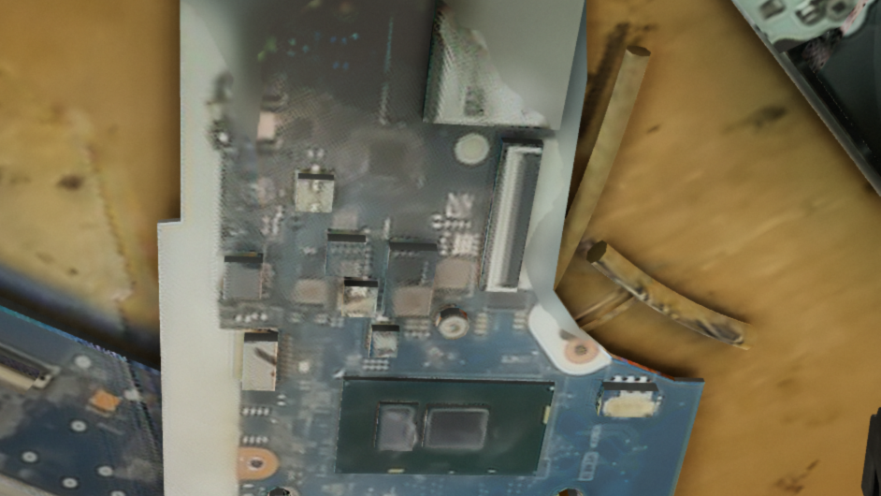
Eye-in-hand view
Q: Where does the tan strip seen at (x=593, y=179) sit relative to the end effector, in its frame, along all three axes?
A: 3.3 centimetres to the right / 0.7 centimetres up / 8.7 centimetres forward
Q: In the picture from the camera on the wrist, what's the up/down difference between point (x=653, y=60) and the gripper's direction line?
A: 2.9 centimetres up
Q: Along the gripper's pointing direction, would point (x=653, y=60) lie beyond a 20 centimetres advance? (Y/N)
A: N
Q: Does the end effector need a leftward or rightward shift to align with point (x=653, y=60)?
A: right
